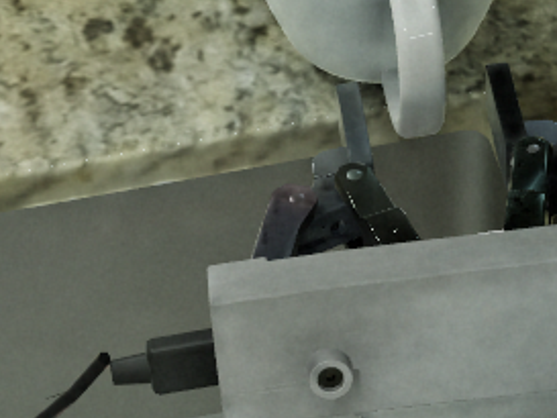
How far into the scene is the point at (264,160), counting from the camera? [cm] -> 97.4
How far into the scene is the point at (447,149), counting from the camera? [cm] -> 99.3
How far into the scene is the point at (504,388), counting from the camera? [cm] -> 74.5
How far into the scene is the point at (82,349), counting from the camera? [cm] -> 102.8
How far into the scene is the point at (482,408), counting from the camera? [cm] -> 75.4
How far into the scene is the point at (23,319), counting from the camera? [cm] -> 101.0
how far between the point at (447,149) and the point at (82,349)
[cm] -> 14.6
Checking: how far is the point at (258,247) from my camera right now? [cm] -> 86.6
